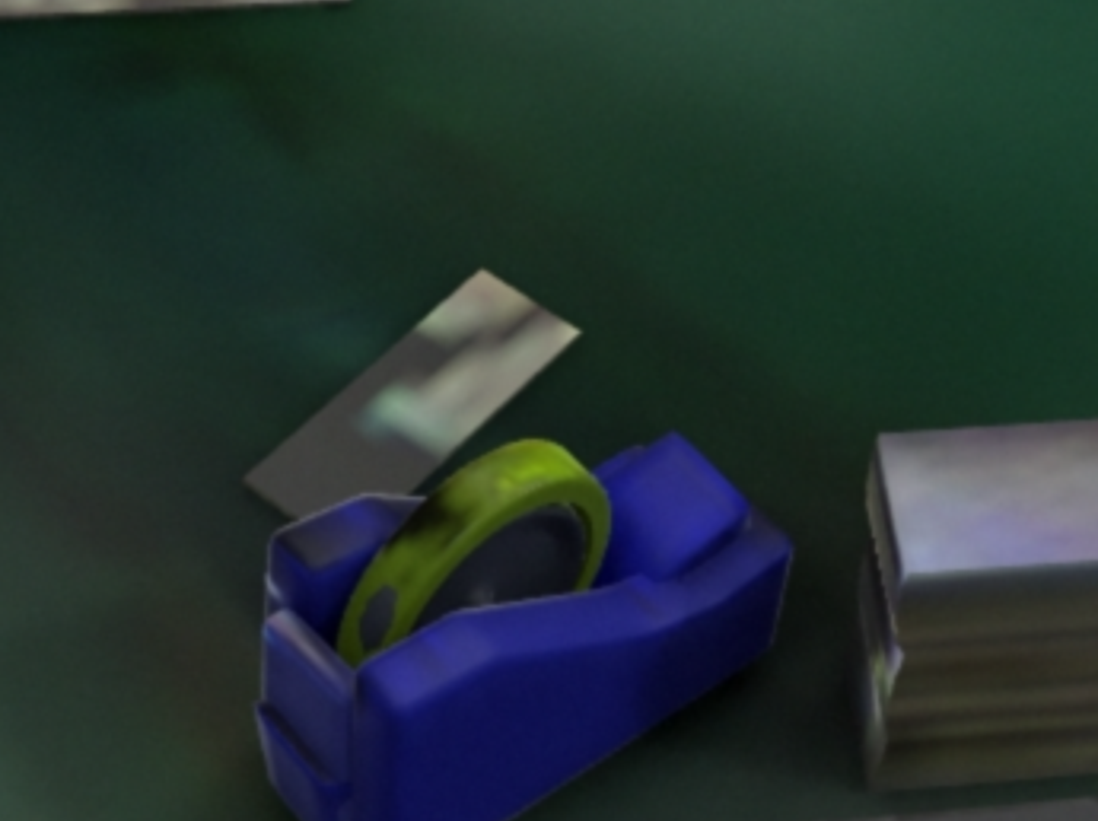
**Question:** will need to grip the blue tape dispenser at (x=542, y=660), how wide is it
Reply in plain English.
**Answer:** The blue tape dispenser at (x=542, y=660): about 17.6 cm.

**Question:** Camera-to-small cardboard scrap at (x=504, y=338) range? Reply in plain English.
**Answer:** Its depth is about 108.2 cm.

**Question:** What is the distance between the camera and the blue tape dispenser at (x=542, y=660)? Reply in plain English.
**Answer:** Approximately 87.7 cm.

